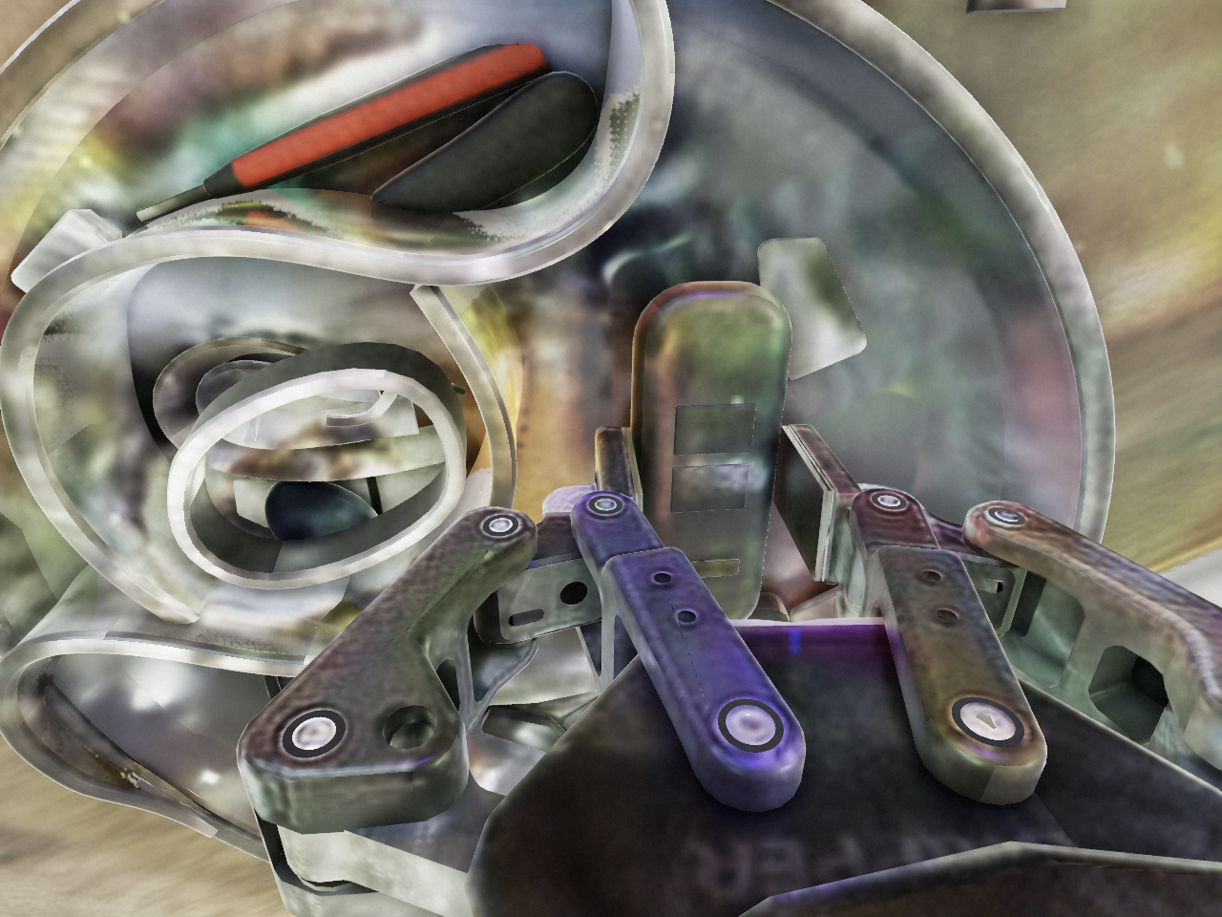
Input: Could you tell me how long the dark grey bar near x=528, y=130 is in the real world? Give it in centimetres.
Output: ~4.3 centimeters
Input: I'm about to grab the pale oval ring near x=389, y=539. How wide is it? Give it in centimetres.
Output: ~7.3 centimeters
Input: What's the depth of the dark grey bar near x=528, y=130 in this frame? Give it in centimetres.
Output: ~13.9 centimeters
